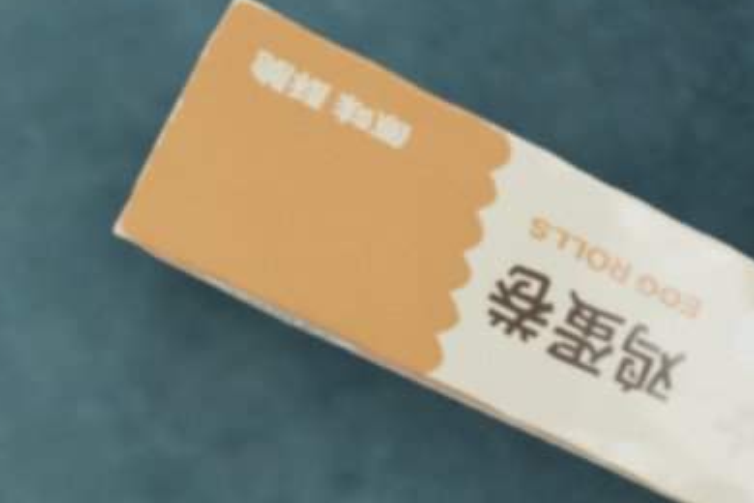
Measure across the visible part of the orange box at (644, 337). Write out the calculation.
Actual size ≈ 5.3 cm
Edges: (584, 458), (697, 231)
Size in pixels = √((697 − 584)² + (458 − 231)²) = 254 px
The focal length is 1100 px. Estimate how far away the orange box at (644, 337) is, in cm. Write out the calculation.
Distance = focal length × actual size ÷ size in pixels = 1100 × 5.3 ÷ 254 = 23.0 cm
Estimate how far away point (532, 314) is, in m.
0.221
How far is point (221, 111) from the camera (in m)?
0.208
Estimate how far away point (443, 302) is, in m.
0.217
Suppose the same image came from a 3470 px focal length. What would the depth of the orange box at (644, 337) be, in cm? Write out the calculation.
Distance = focal length × actual size ÷ size in pixels = 3470 × 5.3 ÷ 254 = 72.4 cm
